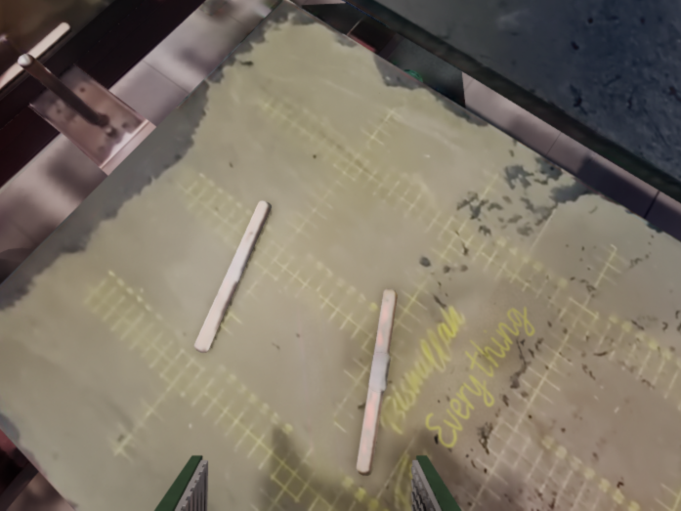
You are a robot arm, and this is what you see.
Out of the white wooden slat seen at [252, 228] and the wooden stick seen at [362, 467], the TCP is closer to the wooden stick.
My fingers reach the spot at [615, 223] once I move 24.5 cm to the right, 12.0 cm up and 10.0 cm forward.
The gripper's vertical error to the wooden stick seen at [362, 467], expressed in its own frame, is 4.7 cm down.
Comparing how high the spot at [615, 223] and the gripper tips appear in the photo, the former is higher.
